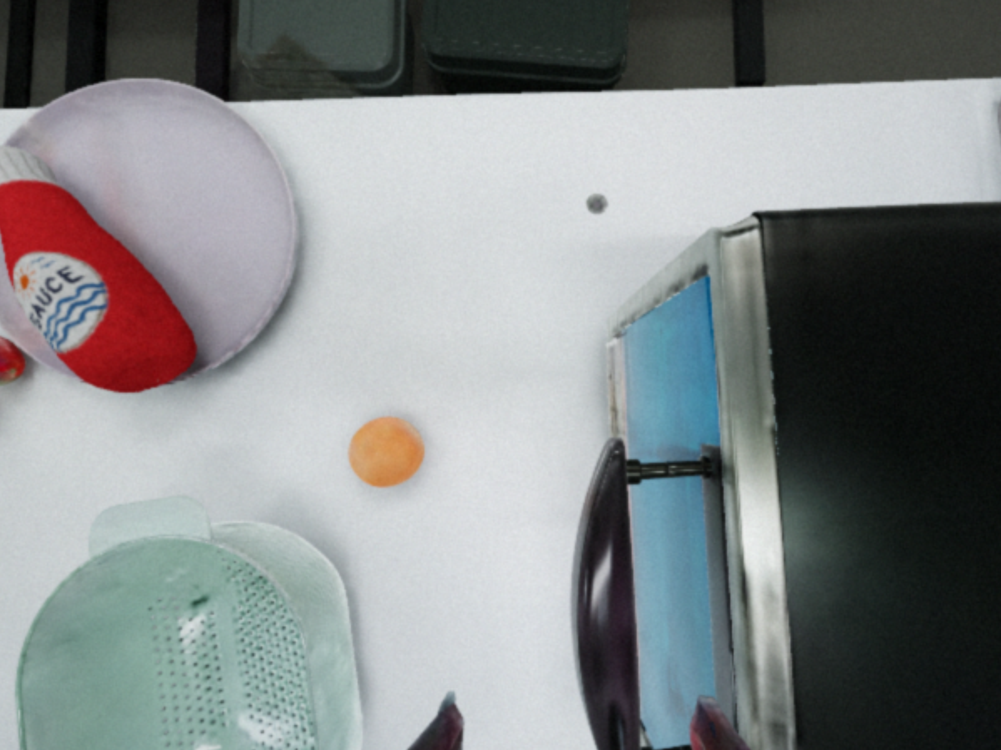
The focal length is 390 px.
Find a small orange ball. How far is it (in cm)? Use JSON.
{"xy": [403, 455], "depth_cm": 31.5}
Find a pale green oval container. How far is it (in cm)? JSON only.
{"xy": [97, 612], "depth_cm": 27.7}
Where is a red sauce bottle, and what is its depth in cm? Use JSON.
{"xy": [127, 318], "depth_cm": 28.0}
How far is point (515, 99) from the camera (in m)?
0.370
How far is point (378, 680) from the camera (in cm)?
34.0
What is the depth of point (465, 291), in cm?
35.9
